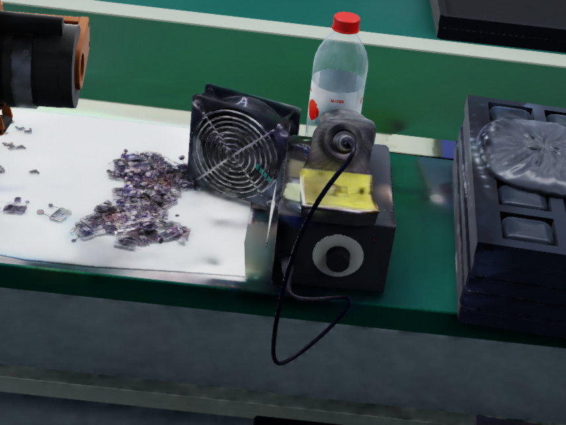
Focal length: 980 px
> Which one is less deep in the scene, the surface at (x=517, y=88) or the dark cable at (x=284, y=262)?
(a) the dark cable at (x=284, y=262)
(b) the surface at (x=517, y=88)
a
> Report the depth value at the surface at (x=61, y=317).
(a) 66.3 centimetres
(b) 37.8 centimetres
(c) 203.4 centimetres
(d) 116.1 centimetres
c
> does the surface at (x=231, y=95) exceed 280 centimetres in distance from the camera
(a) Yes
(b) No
b
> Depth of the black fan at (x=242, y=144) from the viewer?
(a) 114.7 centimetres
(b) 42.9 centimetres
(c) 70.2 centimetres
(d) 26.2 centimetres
a
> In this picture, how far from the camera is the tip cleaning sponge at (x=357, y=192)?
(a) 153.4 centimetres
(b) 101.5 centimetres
b
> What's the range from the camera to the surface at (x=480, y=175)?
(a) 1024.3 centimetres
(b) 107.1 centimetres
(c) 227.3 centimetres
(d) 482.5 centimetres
b
